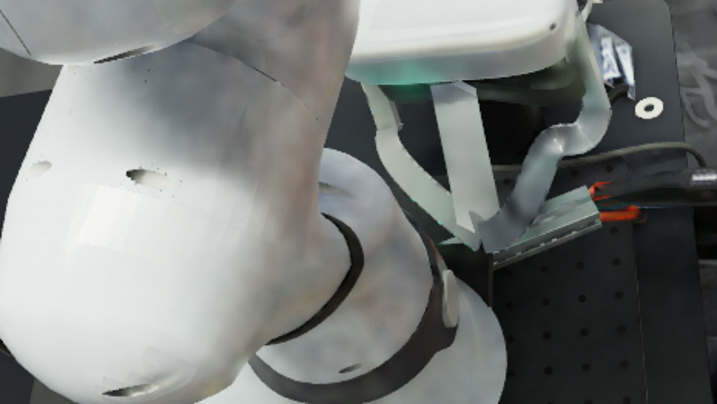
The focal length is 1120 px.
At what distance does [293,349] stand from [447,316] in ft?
0.365

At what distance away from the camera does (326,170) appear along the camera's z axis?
0.564 m

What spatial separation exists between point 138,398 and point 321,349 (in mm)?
164

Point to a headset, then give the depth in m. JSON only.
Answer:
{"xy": [471, 28], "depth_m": 0.664}

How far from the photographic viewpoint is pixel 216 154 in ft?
1.361

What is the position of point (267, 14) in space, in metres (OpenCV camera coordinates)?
(-0.034, -0.071, 0.423)

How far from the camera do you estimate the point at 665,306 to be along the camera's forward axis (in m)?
0.774

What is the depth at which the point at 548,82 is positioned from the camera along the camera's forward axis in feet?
2.450

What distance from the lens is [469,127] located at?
744 mm

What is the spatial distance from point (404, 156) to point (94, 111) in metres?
0.394

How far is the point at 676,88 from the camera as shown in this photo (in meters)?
0.852

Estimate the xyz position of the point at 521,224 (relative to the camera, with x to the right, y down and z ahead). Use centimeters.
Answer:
(10.4, 1.4, 70.5)

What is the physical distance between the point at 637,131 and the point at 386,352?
341 mm

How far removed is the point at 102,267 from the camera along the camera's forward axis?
395 mm

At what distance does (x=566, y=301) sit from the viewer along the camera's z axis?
30.75 inches
